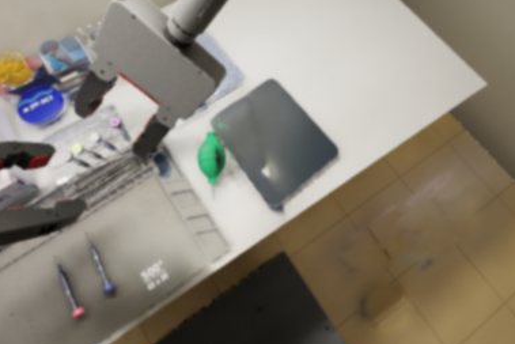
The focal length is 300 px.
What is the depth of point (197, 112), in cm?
69.9
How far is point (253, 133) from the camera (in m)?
0.672
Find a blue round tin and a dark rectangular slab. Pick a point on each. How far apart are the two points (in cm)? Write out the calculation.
Blue round tin: at (46, 99), depth: about 67.7 cm
Dark rectangular slab: at (296, 151), depth: about 66.0 cm
Offset in the image plane: about 56.5 cm
Depth offset = 67.7 - 66.0 = 1.7 cm
Distance = sqrt(offset in the image plane^2 + depth offset^2) = sqrt(56.5^2 + 1.7^2) = 56.5 cm
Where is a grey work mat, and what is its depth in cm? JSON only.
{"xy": [6, 318], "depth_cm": 55.2}
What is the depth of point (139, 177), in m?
0.644
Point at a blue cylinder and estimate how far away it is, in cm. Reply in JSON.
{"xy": [49, 48], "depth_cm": 65.5}
